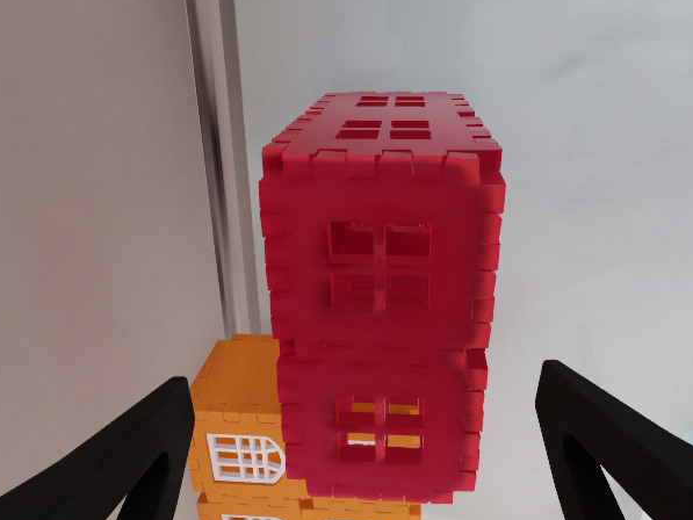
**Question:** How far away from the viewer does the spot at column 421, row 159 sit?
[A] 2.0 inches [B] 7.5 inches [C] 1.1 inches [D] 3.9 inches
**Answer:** D

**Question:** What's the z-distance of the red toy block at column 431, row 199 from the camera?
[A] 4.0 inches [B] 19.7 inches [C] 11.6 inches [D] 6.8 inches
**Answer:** A

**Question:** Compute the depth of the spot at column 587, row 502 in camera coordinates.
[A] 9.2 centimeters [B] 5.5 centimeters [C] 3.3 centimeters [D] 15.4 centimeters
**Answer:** A

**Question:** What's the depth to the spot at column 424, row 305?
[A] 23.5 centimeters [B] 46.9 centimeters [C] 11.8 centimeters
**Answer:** C

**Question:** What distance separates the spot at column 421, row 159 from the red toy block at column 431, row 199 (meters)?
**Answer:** 0.009 meters

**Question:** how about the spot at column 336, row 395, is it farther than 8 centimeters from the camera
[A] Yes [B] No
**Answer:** A

